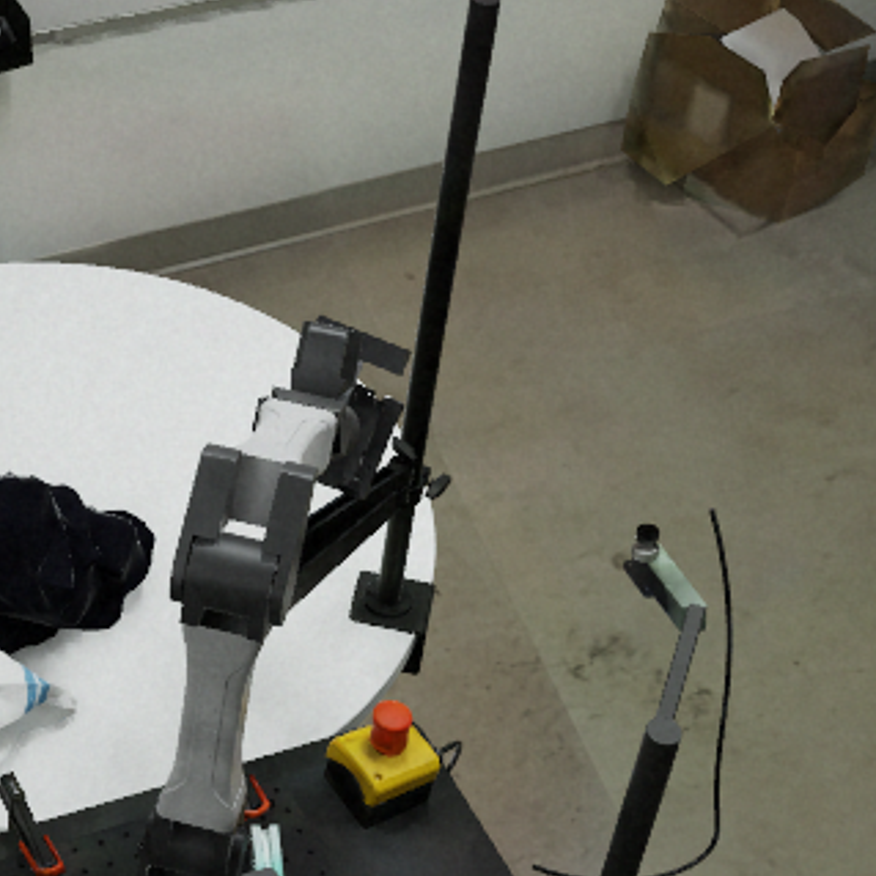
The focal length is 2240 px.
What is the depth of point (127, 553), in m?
2.38
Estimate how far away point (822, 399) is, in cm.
387.3
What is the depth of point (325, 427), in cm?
188.8
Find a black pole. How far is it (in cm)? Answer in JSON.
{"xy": [459, 168], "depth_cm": 204.5}
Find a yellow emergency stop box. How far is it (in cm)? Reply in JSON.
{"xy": [410, 773], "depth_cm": 207.2}
